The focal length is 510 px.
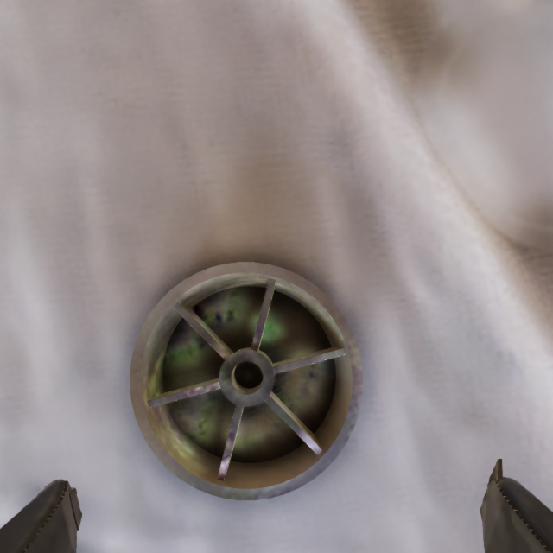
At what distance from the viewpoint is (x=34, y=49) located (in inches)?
5.58

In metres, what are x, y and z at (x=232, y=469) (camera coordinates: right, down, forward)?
(-0.011, 0.047, 0.124)

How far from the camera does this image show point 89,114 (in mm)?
140

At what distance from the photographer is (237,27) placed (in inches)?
5.63

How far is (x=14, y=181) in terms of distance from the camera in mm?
138

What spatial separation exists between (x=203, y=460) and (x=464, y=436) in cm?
6.7

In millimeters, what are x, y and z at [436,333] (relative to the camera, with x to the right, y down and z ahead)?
(42, 15, 135)

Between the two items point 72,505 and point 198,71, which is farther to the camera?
point 198,71

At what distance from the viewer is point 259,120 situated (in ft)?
0.461

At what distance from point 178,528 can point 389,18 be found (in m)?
0.148

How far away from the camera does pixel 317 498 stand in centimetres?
13.1

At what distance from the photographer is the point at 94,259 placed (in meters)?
0.136

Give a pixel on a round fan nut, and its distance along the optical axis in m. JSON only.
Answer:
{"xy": [225, 406], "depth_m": 0.130}

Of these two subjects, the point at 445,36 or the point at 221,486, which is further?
the point at 445,36

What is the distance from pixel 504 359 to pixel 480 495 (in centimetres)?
3.6

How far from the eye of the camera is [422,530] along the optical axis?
13.0cm

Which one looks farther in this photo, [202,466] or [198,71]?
[198,71]

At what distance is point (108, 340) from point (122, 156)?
50mm
